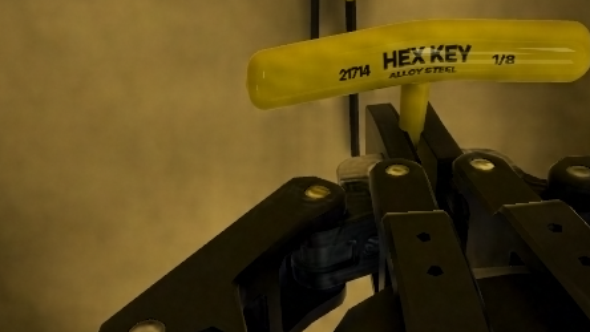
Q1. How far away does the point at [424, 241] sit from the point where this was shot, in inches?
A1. 3.9

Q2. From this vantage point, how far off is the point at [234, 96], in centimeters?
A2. 21.5

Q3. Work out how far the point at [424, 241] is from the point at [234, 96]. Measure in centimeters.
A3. 12.9

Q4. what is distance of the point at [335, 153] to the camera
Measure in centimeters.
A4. 23.2

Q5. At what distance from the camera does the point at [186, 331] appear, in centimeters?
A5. 8.8

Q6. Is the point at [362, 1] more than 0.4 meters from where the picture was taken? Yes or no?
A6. no

